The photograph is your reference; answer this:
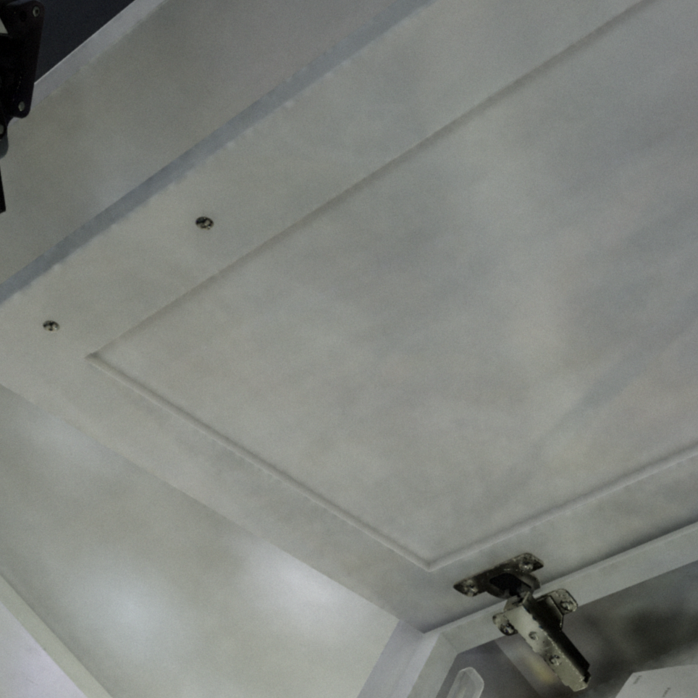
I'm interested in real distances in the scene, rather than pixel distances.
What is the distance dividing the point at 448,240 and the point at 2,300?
24.4 centimetres

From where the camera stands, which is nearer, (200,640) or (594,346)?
(594,346)

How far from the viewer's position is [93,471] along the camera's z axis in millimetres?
1333

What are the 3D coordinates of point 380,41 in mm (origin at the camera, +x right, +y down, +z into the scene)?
(14, -134, 793)

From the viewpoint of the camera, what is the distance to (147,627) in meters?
1.40

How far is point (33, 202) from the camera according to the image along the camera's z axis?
3.992ft

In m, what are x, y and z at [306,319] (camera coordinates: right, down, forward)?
(-0.022, -0.015, 0.959)

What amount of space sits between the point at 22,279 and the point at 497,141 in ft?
0.90

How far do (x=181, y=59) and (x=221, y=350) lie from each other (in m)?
0.22

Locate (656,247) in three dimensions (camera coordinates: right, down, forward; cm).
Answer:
(15.1, -4.9, 88.7)

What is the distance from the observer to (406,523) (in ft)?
3.62

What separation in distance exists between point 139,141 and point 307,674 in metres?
0.44

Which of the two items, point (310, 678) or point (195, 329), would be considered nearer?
point (195, 329)

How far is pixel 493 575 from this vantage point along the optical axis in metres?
1.12

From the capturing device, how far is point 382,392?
39.44 inches

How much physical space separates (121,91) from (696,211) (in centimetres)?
42.5

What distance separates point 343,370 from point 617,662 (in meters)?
0.33

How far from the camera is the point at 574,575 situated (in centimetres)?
110.9

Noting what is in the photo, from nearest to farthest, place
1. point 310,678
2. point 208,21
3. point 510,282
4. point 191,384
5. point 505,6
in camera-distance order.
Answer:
point 505,6, point 510,282, point 191,384, point 208,21, point 310,678

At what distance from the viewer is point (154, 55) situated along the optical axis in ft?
3.66

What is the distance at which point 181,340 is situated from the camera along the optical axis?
984 mm

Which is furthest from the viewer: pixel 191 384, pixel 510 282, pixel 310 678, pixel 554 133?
pixel 310 678

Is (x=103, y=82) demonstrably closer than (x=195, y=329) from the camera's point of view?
No
